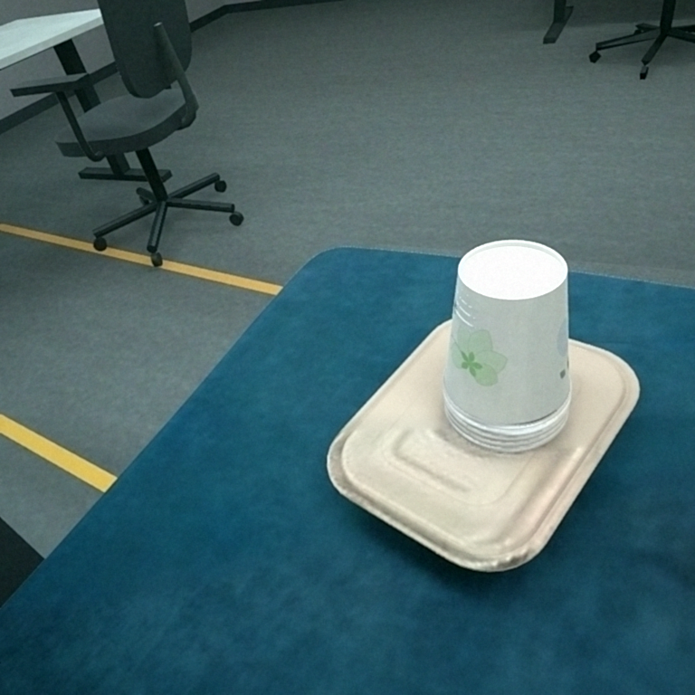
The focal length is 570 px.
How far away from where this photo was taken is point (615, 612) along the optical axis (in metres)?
0.29

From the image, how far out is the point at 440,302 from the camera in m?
0.50

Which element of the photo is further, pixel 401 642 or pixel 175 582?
pixel 175 582

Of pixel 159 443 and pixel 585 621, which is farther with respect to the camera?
pixel 159 443

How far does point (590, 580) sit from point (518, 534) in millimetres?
62

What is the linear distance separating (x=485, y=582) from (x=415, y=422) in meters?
0.10

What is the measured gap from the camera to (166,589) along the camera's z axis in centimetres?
34.5

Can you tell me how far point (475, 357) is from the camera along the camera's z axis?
285 millimetres

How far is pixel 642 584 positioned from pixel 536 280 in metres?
0.17

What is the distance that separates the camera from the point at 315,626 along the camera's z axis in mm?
312

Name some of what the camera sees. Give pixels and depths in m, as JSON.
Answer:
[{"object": "paper cup", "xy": [483, 363], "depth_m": 0.283}, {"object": "white cup", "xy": [491, 448], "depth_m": 0.313}]

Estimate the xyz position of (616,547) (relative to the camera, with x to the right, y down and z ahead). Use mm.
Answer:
(149, 110, 315)

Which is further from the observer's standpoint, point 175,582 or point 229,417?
point 229,417

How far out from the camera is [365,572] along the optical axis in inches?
13.00

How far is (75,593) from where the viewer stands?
354mm

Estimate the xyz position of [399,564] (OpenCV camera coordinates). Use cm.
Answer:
(3.0, 12.6, 33.0)

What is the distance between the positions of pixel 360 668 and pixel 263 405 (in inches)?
8.18

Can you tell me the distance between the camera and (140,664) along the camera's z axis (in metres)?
0.31
